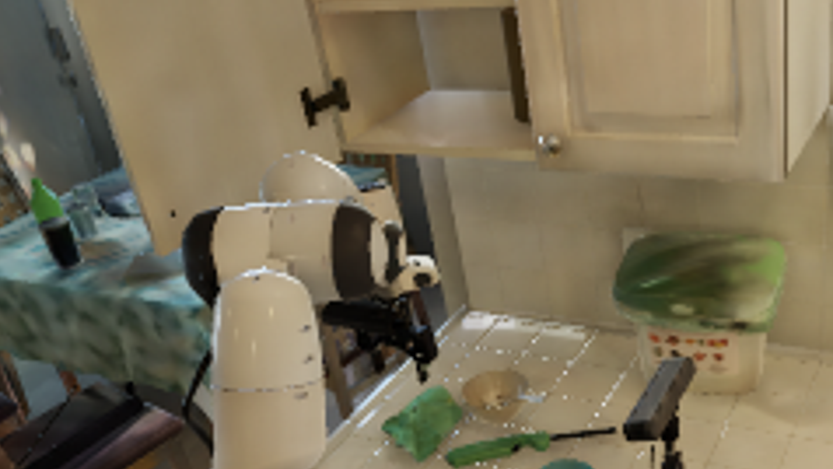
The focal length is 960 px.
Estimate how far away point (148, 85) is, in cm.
133.3
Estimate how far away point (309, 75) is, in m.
1.571
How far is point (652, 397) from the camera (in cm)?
125.8
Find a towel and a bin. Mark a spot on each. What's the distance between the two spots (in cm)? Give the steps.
Towel: at (442, 414), depth ≈ 176.0 cm
Bin: at (663, 288), depth ≈ 163.0 cm
Difference in the image plane ≈ 44.6 cm
Depth difference = 176.0 − 163.0 = 13.0 cm
Distance = √(difference in the image plane² + depth difference²) = √(44.6² + 13.0²) = 46.5 cm
